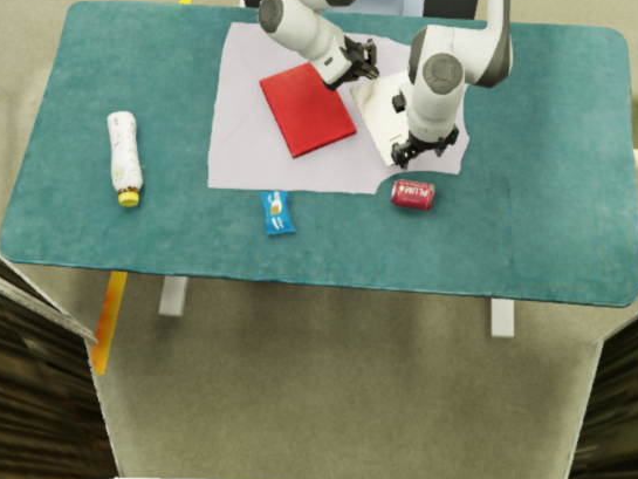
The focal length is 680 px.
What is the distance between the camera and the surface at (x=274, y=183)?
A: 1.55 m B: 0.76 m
A

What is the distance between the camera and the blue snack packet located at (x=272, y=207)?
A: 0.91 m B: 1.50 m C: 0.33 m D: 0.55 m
B

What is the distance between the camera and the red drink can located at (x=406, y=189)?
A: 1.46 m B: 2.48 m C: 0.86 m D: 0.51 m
A

